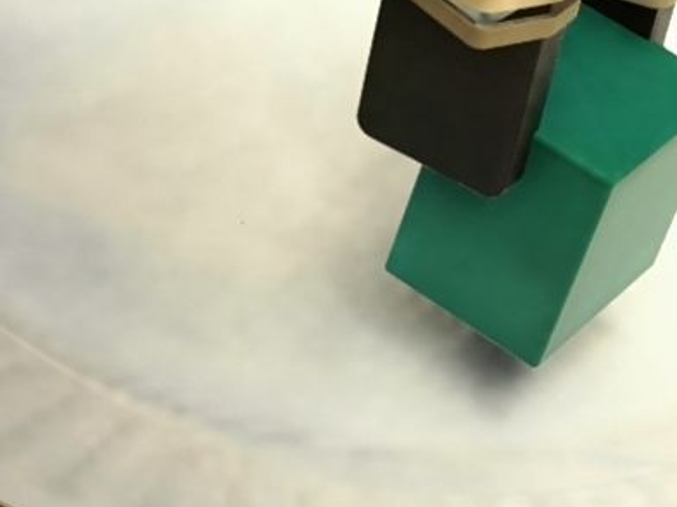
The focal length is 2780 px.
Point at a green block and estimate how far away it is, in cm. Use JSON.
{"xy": [569, 256], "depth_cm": 34.6}
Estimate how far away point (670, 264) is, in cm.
40.1
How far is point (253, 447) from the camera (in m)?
0.34
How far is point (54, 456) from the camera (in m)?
0.32
